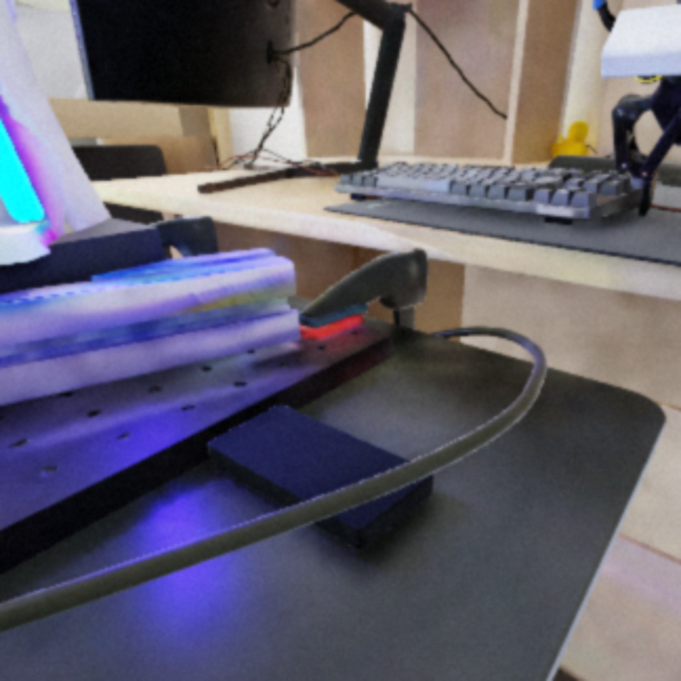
How much further from the camera does the spot at [421, 265] appear to be than the spot at [442, 442], in cm? Tell me briefly. Answer: About 12.0 cm.
Measure the straight-line distance from the spot at [444, 72] to the spot at [442, 442]. Answer in cm. Tell me briefly. Answer: They're about 128.2 cm apart.
Depth estimate for the spot at [267, 471], please. Answer in cm. Tell me briefly. Answer: The spot at [267, 471] sits about 16.1 cm away.
Distance from the spot at [43, 326] to the spot at [623, 30], in cm? Tell me briefly. Answer: Close to 37.8 cm.
What's the distance between the spot at [267, 471] and the spot at [421, 265], in cm? Tell me briefly. Answer: Approximately 19.0 cm.
What distance separates the spot at [444, 72] from the camera, in cm? Tell me briefly. Answer: 122.8 cm.
How far does the spot at [623, 30] lie from the point of view of this shot, in cm? Tell me briefly. Answer: It's roughly 31.0 cm from the lens.
